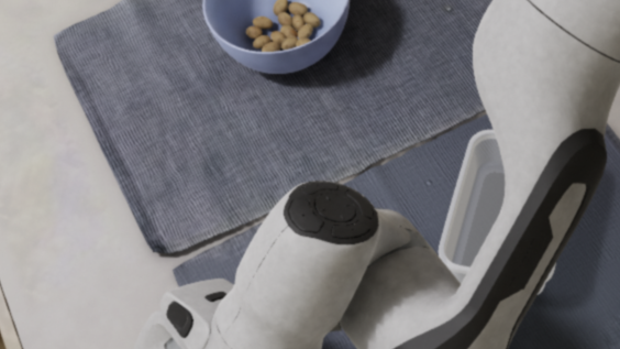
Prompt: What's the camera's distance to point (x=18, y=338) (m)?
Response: 1.180

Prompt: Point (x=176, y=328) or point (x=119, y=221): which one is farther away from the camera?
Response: point (x=119, y=221)

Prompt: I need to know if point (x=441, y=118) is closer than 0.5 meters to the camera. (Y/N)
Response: N.

